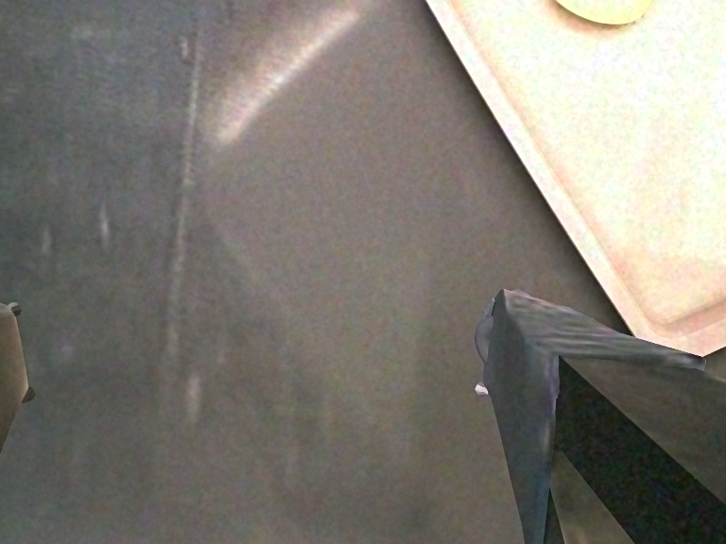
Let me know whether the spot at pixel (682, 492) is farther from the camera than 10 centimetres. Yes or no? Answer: no
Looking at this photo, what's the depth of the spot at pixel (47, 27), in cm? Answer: About 36.9 centimetres.
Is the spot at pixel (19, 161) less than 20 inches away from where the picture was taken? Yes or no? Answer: yes
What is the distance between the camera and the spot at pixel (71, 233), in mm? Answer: 366 millimetres or so.
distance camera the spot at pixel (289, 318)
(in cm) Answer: About 37.0 centimetres.
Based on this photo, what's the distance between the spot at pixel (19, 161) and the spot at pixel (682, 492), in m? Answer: Close to 0.362 metres.
